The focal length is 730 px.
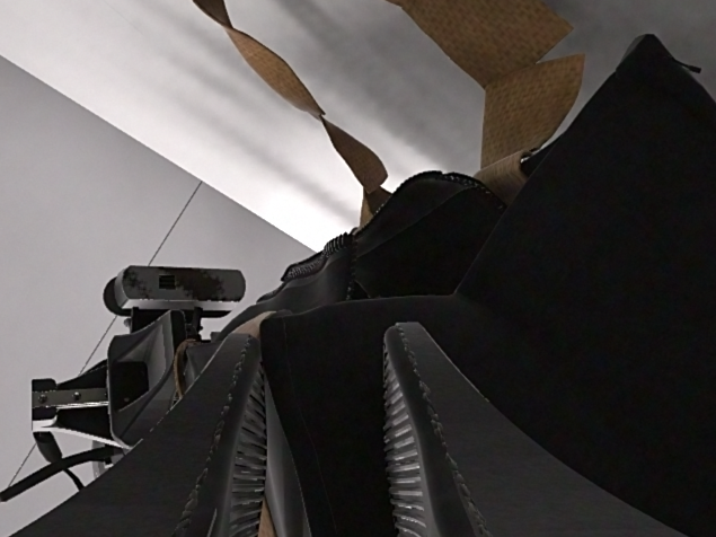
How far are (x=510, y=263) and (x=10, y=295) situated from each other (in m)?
0.76

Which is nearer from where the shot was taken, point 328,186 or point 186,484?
point 186,484

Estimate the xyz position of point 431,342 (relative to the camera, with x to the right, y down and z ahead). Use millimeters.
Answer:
(10, 11, 107)

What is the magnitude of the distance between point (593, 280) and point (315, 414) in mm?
66

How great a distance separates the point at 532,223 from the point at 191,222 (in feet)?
2.38

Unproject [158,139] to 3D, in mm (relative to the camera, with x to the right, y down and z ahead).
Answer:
(-204, -132, 732)

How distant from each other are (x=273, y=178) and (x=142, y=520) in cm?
55.0

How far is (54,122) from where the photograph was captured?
0.81 metres

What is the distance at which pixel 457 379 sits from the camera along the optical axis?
0.10m

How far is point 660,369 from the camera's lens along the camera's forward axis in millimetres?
139

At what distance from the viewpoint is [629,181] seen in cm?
14.4

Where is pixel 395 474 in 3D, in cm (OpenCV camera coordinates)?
(0.5, 3.0, 11.0)

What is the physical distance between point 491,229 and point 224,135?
0.40 meters

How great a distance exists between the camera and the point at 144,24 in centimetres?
40.3

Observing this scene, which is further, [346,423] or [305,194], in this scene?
[305,194]

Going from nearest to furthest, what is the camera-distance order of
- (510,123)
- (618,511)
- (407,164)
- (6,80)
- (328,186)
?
1. (618,511)
2. (510,123)
3. (407,164)
4. (328,186)
5. (6,80)

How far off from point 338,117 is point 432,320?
0.24m

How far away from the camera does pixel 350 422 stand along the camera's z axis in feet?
0.39

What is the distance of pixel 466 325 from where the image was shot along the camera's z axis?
6.03 inches

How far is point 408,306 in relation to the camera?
0.15 meters

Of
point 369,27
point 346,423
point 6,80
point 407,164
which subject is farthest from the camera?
point 6,80

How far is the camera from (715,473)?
13.0 centimetres

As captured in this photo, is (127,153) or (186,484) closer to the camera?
(186,484)
